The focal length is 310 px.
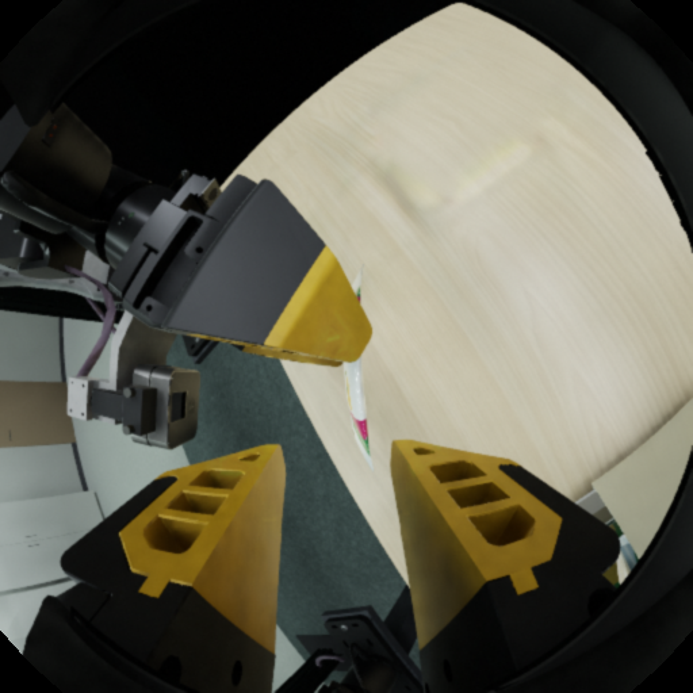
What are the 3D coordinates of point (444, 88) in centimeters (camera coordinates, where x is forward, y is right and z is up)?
(28.1, 12.4, 32.7)

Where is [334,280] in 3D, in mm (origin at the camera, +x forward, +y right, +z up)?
(95, -4, 21)

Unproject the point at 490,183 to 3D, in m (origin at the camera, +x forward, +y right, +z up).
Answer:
(0.258, 0.146, 0.165)

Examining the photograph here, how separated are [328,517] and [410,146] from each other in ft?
3.885

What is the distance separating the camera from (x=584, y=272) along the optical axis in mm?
215

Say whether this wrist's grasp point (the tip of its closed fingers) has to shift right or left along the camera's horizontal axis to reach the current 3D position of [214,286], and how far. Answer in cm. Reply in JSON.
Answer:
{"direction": "left", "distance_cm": 3.7}

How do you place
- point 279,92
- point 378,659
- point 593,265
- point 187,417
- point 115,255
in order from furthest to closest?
1. point 279,92
2. point 378,659
3. point 593,265
4. point 187,417
5. point 115,255

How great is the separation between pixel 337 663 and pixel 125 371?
1752 mm

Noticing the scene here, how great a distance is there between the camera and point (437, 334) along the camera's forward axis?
279mm

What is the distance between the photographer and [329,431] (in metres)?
0.326

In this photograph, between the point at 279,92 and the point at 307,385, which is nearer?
the point at 307,385

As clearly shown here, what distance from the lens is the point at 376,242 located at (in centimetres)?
31.4

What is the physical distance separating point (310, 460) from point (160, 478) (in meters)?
1.135

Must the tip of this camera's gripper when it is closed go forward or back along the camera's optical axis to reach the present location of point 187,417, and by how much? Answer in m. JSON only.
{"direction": "forward", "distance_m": 0.059}

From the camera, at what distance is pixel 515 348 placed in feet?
0.802

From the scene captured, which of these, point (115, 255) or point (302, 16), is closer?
point (115, 255)

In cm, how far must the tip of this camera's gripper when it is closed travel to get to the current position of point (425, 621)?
5.7

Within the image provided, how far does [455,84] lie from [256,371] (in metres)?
1.205

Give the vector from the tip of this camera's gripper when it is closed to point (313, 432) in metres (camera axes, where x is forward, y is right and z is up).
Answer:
(1.025, -0.120, -0.287)

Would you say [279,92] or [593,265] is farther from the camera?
[279,92]

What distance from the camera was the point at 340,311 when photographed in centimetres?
10.1

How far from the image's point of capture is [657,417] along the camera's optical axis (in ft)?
0.561

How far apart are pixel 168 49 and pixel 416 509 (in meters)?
1.331

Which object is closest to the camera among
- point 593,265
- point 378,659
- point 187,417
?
point 187,417

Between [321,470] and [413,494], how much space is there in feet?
3.664

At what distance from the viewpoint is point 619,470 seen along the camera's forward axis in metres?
0.163

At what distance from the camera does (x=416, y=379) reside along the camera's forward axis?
0.286 meters
